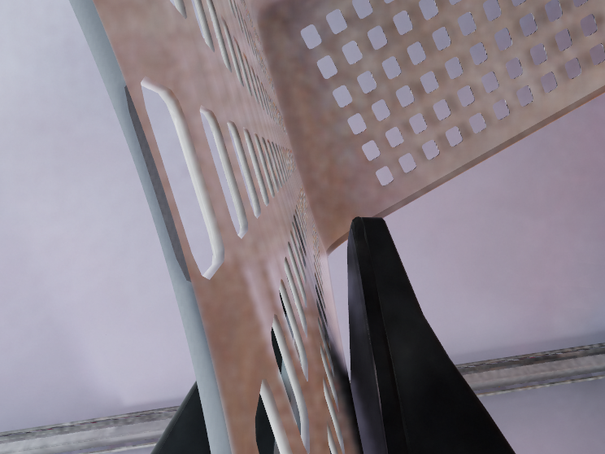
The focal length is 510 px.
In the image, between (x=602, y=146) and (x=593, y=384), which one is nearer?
(x=602, y=146)

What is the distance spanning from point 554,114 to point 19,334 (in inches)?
15.22

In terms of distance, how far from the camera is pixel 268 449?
6.2cm

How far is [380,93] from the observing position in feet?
0.733

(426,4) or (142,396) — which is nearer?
(426,4)

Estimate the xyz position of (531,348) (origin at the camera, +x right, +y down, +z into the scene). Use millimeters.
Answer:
(200, 106, 449)

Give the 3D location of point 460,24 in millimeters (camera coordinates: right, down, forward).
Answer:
(87, -111, 281)

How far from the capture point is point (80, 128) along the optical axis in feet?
0.967

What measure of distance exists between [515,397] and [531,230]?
0.521ft

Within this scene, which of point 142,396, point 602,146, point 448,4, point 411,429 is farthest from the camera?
point 142,396

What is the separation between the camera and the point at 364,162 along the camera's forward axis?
0.233 m

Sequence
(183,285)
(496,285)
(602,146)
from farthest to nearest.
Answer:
(496,285) → (602,146) → (183,285)

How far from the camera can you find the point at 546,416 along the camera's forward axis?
1.420ft

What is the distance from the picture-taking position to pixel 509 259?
395 mm

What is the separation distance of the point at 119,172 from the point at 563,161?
0.290 meters

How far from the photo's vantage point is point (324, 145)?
227mm

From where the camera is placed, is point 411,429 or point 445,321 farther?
point 445,321

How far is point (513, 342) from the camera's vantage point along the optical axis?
0.444m

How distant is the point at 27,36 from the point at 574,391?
1.580 ft

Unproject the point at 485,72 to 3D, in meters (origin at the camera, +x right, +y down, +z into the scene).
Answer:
(0.081, -0.069, 0.227)

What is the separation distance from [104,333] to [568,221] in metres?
0.360

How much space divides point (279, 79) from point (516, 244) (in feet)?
0.849

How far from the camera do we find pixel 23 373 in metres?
0.411
